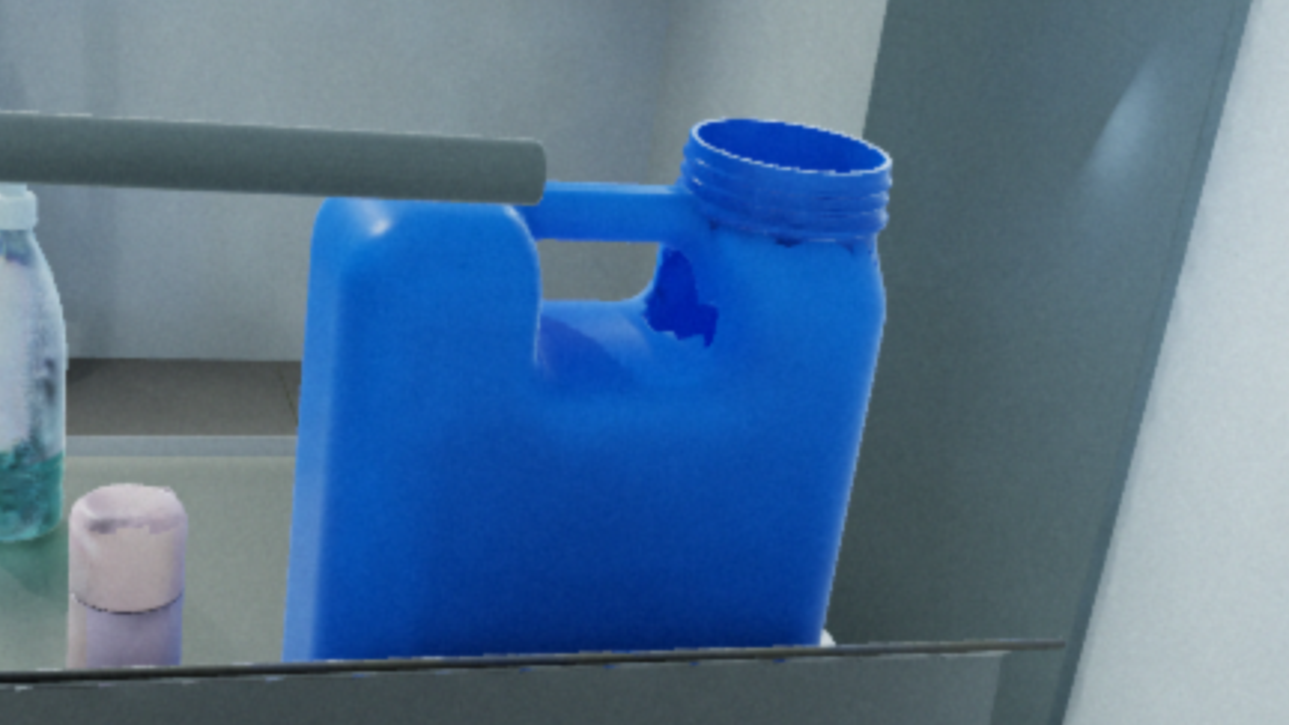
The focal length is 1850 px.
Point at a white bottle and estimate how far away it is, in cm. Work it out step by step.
Pixel: (13, 431)
Endpoints: (8, 229), (8, 539)
Apparent span = 539 − 229 = 310 px
Actual span ≈ 22.6 cm
Depth = focal length × actual span / apparent span = 1850 × 22.6 / 310 = 134.9 cm
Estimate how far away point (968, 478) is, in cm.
274.4
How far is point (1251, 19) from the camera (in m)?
2.162
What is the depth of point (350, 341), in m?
0.971
